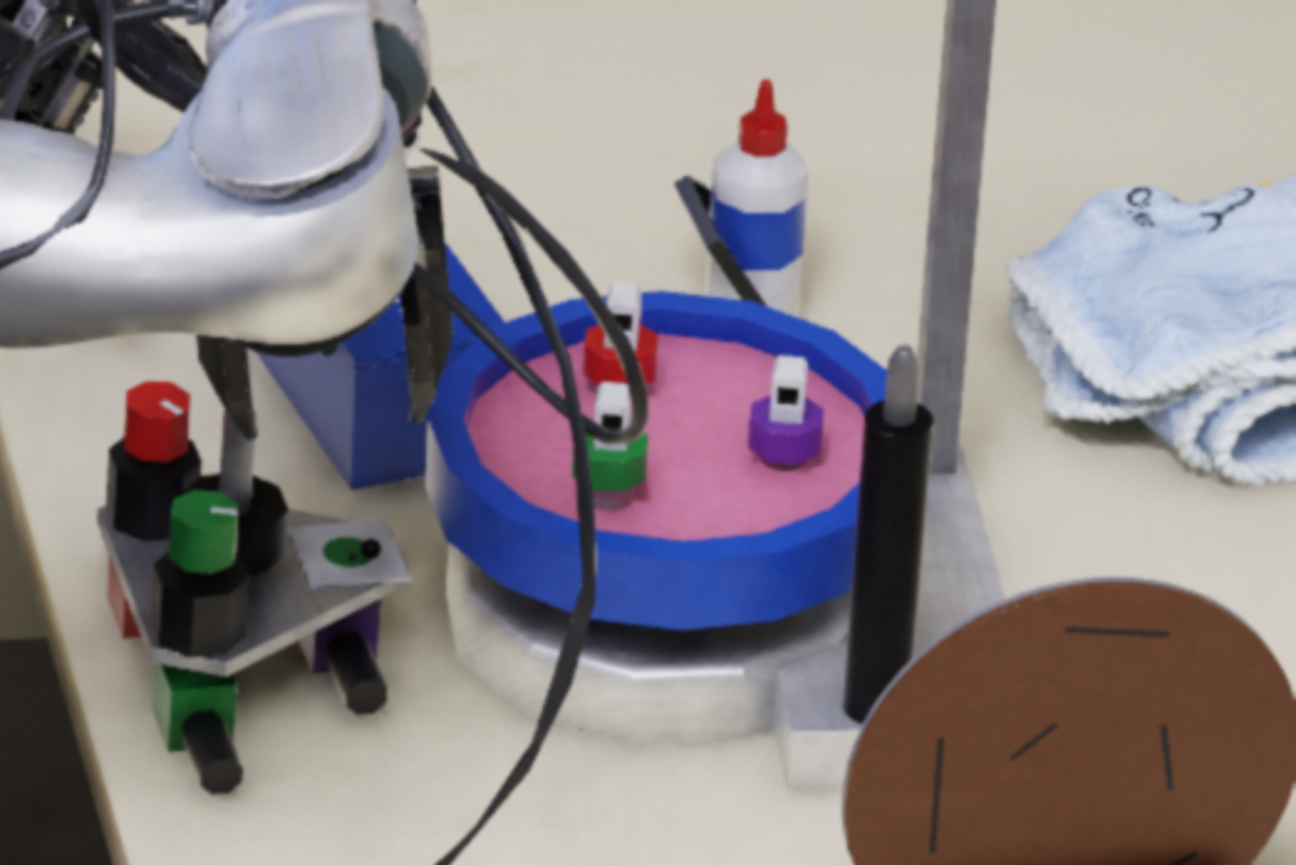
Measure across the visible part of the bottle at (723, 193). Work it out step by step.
Physical size ≈ 4.6 cm
Edge pixels: (676, 190), (807, 200)
Size in the image = sqrt((807 - 676)^2 + (200 - 190)^2) = 131 px
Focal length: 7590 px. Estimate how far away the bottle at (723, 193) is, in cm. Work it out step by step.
Distance = focal length * physical size / size in the image = 7590 * 4.6 / 131 = 266.5 cm
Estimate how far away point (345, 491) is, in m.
2.612
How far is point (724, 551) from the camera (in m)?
2.444
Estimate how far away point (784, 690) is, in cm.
248.0
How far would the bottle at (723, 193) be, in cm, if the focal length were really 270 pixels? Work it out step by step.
Distance = focal length * physical size / size in the image = 270 * 4.6 / 131 = 9.5 cm
